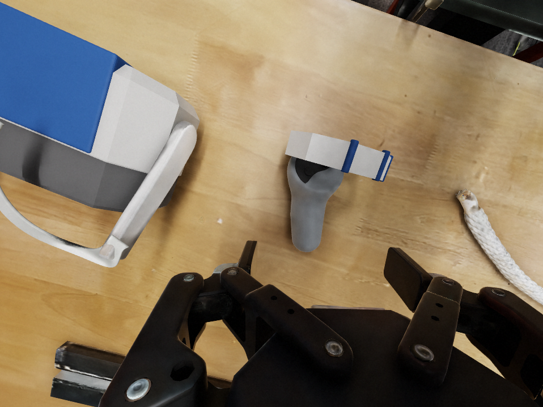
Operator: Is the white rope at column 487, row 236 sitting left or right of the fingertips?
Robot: Right
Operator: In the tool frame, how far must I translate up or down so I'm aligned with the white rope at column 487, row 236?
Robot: Down: 26 mm
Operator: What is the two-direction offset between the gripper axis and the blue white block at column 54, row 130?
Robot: Left: 177 mm, up: 79 mm
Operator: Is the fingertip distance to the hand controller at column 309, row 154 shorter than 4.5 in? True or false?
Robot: True
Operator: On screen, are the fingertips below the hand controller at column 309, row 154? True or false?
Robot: True
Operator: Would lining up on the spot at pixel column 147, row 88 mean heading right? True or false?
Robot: False
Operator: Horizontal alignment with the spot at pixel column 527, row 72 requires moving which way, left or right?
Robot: Right
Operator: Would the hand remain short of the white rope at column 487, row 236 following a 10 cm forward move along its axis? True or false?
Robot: False
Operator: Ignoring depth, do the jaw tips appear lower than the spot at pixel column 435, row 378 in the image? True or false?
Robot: False
